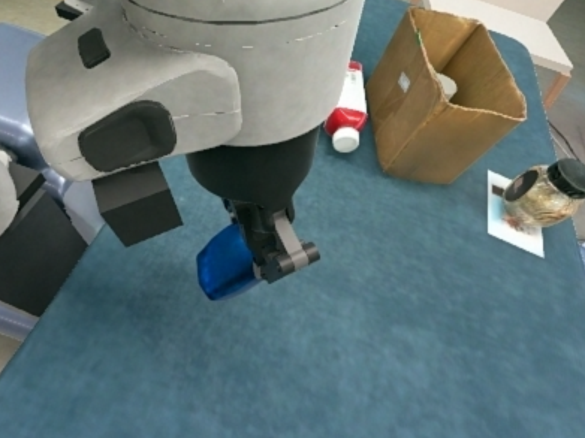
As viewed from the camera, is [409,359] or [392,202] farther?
[392,202]

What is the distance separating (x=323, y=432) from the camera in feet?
1.126

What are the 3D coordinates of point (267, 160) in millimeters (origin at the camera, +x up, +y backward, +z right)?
(26, -139, -12)

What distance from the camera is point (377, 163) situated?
1.840ft

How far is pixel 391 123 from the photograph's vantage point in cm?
54.1

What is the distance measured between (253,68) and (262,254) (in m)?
0.157

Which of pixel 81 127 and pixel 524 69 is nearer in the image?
pixel 81 127

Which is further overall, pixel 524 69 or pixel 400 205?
pixel 524 69

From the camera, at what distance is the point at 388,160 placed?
0.534m

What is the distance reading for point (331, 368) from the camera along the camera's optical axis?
377 mm

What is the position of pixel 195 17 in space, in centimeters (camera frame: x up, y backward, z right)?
(5.5, -8.2, -2.7)

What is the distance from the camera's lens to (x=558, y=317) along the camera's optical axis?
498 mm

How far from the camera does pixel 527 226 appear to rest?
571mm

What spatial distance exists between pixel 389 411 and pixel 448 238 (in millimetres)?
273

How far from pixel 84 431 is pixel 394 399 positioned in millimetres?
333

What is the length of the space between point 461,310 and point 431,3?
1710 mm

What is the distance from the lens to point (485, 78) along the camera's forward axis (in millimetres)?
532
